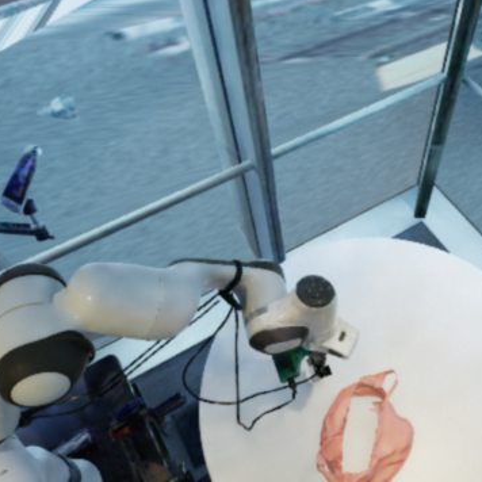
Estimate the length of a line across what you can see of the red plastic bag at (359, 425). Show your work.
Actual size: about 21.0 cm
Edge pixels: (322, 425), (411, 425)
Apparent size = 411 - 322 = 89 px
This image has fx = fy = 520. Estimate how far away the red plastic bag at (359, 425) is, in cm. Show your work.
Depth = focal length * actual size / apparent size = 520 * 21.0 / 89 = 122.7 cm
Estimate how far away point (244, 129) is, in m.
1.76
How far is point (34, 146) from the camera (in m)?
1.31
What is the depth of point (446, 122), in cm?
225.9
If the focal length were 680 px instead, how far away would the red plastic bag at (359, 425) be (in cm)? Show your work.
Depth = focal length * actual size / apparent size = 680 * 21.0 / 89 = 160.4 cm
